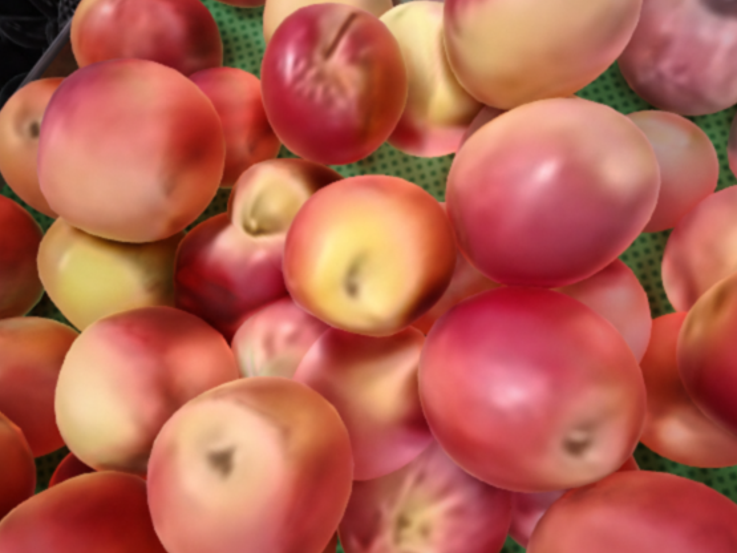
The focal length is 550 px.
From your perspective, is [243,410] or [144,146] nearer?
[243,410]

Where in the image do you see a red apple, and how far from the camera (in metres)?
(142,184), 0.215 metres

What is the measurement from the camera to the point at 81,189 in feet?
0.71

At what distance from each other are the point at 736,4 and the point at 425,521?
267 millimetres

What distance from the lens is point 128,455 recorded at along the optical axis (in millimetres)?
214

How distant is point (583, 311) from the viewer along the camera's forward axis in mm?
196

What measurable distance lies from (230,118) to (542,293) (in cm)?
17.2

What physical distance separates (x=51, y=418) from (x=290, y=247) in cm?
15.2

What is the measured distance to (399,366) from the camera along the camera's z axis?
0.22m

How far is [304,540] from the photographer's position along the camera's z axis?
17.2 cm

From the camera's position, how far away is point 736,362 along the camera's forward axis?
0.653ft

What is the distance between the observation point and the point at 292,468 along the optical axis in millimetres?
167

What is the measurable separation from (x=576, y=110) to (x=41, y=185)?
0.21 metres

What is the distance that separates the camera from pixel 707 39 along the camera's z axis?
0.862 ft

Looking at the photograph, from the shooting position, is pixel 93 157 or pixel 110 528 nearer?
pixel 110 528

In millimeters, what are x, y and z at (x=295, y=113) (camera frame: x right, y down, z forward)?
(-31, -70, 236)

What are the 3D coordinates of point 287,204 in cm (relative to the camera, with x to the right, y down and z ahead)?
(-3.7, -3.3, 24.7)
